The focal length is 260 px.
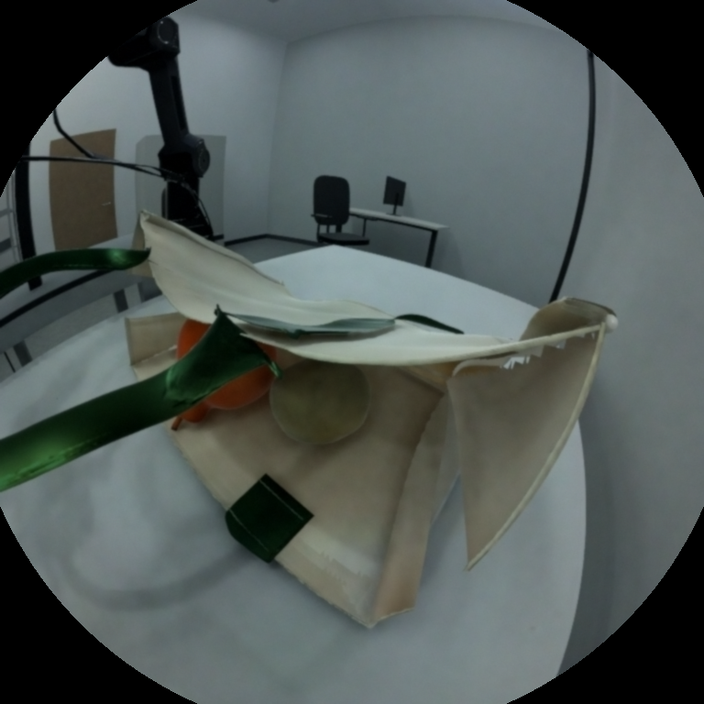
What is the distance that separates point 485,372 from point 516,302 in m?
0.484

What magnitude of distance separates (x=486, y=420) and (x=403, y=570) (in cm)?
7.0

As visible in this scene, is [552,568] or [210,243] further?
[210,243]

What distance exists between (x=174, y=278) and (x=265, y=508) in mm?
152

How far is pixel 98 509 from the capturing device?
9.9 cm

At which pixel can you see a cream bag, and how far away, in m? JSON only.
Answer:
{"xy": [368, 546], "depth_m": 0.120}

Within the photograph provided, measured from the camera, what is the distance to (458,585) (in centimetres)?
10.4

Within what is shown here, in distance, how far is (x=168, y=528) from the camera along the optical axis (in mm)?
110

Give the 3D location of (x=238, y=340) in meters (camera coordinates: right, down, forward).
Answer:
(-0.032, -0.003, 0.070)

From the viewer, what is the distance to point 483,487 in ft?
0.197

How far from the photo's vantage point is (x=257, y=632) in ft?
0.242

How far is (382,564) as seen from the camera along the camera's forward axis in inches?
4.44

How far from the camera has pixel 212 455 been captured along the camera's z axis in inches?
5.98

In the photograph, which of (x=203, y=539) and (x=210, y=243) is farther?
(x=210, y=243)

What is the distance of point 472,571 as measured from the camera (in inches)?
4.36

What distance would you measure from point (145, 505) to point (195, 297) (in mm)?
143

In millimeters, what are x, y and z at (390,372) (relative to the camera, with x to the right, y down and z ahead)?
(35, 18, 234)

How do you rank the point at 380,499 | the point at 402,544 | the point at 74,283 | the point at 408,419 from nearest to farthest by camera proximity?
1. the point at 402,544
2. the point at 380,499
3. the point at 408,419
4. the point at 74,283
